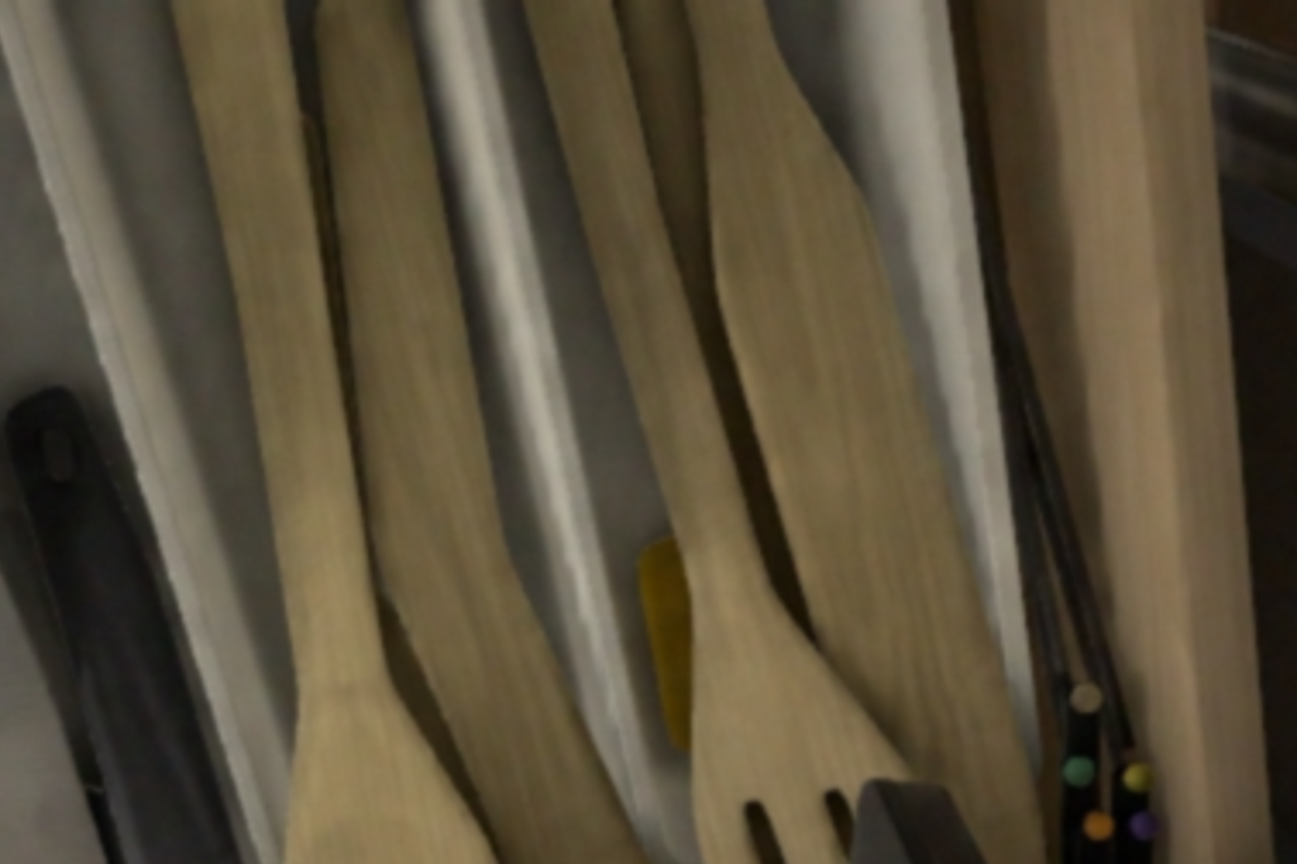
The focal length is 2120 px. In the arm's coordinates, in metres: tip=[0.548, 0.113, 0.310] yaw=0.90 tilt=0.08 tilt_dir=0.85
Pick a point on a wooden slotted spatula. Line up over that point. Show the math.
Wooden slotted spatula: pixel (789, 700)
Going straight down, the gripper lands at: (249, 98)
Offset right in the picture ≈ 0.124 m
Offset up in the picture ≈ -0.135 m
Picture right, in the arm's axes = (cos(yaw), sin(yaw)) = (cos(0.90), sin(0.90)) = (0.622, 0.783)
Picture up, in the arm's axes = (-sin(yaw), cos(yaw)) = (-0.783, 0.622)
Move = offset right × picture right + offset up × picture up = 0.124 × (0.622, 0.783) + (-0.135) × (-0.783, 0.622) = (0.183, 0.013) m
Goal = tip + move = (0.548, 0.113) + (0.183, 0.013) = (0.731, 0.126) m
Distance to move = √(0.183² + 0.013²) = 0.183 m
Lined up before moving (within 0.02 m)? 0.183 ≥ 0.02, so no
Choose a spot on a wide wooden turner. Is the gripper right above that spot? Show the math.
Wide wooden turner: pixel (827, 359)
Going straight down, the gripper lands at: (249, 98)
Offset right in the picture ≈ 0.131 m
Offset up in the picture ≈ -0.058 m
Picture right, in the arm's axes = (cos(yaw), sin(yaw)) = (cos(0.90), sin(0.90)) = (0.622, 0.783)
Picture up, in the arm's axes = (-sin(yaw), cos(yaw)) = (-0.783, 0.622)
Move = offset right × picture right + offset up × picture up = 0.131 × (0.622, 0.783) + (-0.058) × (-0.783, 0.622) = (0.127, 0.066) m
Goal = tip + move = (0.548, 0.113) + (0.127, 0.066) = (0.675, 0.179) m
Distance to move = √(0.127² + 0.066²) = 0.143 m
Lined up (within 0.02 m)? 0.143 ≥ 0.02, so no
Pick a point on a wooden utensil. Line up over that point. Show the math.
Wooden utensil: pixel (483, 662)
Going straight down, the gripper lands at: (249, 98)
Offset right in the picture ≈ 0.052 m
Offset up in the picture ≈ -0.128 m
Picture right, in the arm's axes = (cos(yaw), sin(yaw)) = (cos(0.90), sin(0.90)) = (0.622, 0.783)
Picture up, in the arm's axes = (-sin(yaw), cos(yaw)) = (-0.783, 0.622)
Move = offset right × picture right + offset up × picture up = 0.052 × (0.622, 0.783) + (-0.128) × (-0.783, 0.622) = (0.133, -0.039) m
Goal = tip + move = (0.548, 0.113) + (0.133, -0.039) = (0.681, 0.074) m
Distance to move = √(0.133² + (-0.039)²) = 0.139 m
Lined up before moving (within 0.02 m)? 0.139 ≥ 0.02, so no
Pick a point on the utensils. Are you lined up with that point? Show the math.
Utensils: pixel (8, 617)
Going straight down, the gripper lands at: (249, 98)
Offset right in the picture ≈ -0.060 m
Offset up in the picture ≈ -0.115 m
Picture right, in the arm's axes = (cos(yaw), sin(yaw)) = (cos(0.90), sin(0.90)) = (0.622, 0.783)
Picture up, in the arm's axes = (-sin(yaw), cos(yaw)) = (-0.783, 0.622)
Move = offset right × picture right + offset up × picture up = -0.060 × (0.622, 0.783) + (-0.115) × (-0.783, 0.622) = (0.053, -0.119) m
Goal = tip + move = (0.548, 0.113) + (0.053, -0.119) = (0.601, -0.006) m
Distance to move = √(0.053² + (-0.119)²) = 0.130 m
Lined up (within 0.02 m)? 0.130 ≥ 0.02, so no
